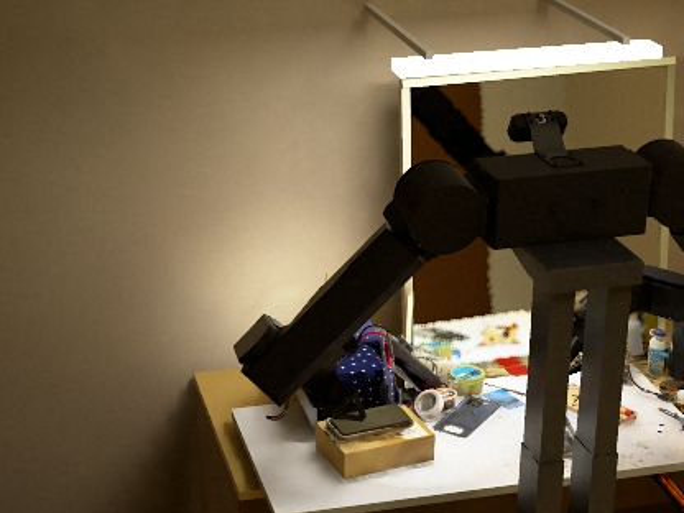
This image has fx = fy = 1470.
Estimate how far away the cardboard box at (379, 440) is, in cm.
282.3
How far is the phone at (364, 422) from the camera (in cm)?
288.4
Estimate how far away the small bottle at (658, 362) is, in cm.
327.9
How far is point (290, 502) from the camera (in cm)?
269.3
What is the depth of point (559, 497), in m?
2.412
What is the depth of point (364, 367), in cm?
286.9
